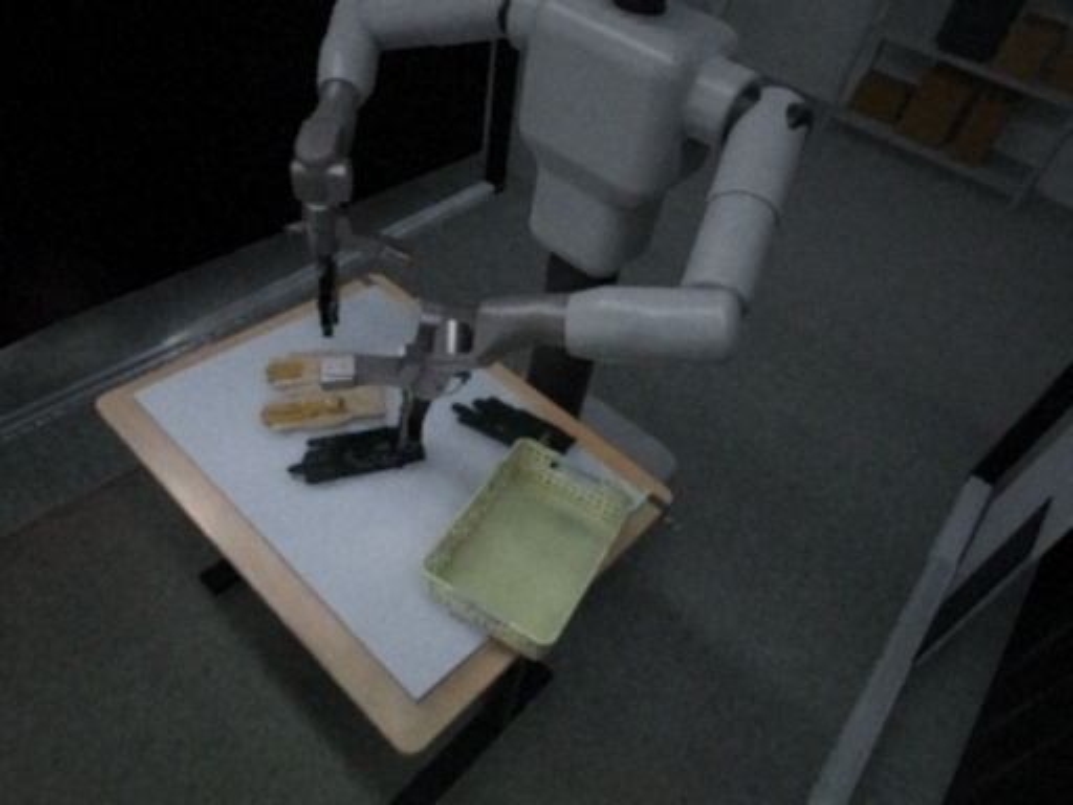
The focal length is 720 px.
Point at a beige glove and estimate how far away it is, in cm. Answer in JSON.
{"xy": [283, 420], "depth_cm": 117.4}
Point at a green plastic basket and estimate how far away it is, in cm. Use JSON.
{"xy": [497, 583], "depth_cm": 103.6}
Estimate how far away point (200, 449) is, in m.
1.127
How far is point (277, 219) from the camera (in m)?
2.199
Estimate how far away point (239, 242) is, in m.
2.139
